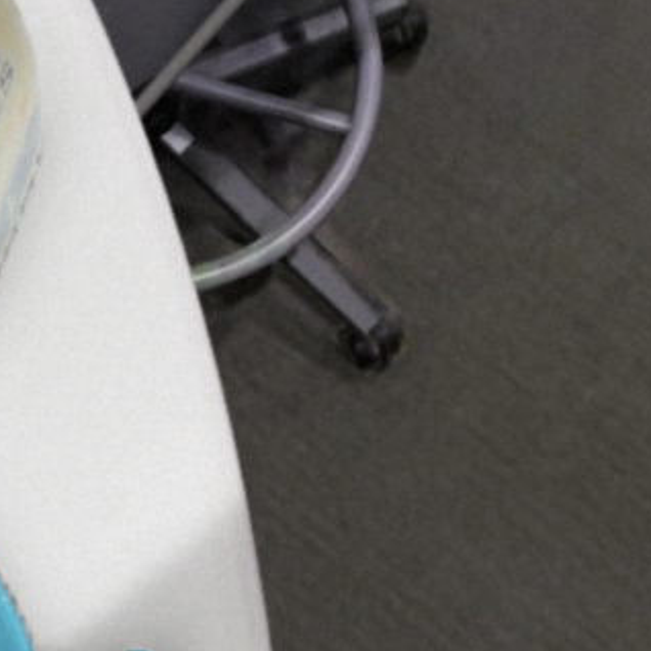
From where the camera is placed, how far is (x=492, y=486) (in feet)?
4.07

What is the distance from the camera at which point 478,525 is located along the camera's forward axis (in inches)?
48.28

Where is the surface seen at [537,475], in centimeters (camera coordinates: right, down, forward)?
(25.6, 18.7, 125.0)

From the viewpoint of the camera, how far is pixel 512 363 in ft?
4.21

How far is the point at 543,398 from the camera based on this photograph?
50.28 inches

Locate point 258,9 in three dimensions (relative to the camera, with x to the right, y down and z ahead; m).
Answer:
(-0.092, -0.407, 1.373)

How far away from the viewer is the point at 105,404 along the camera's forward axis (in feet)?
0.56

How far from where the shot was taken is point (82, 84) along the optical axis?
184mm

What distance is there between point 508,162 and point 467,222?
0.315 feet

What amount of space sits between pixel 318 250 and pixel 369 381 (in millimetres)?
193

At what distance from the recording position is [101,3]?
50.9 cm

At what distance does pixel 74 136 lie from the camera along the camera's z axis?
182 millimetres

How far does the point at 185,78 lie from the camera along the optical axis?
1060 mm

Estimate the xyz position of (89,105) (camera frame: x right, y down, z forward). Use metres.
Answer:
(-0.043, -0.039, 0.184)
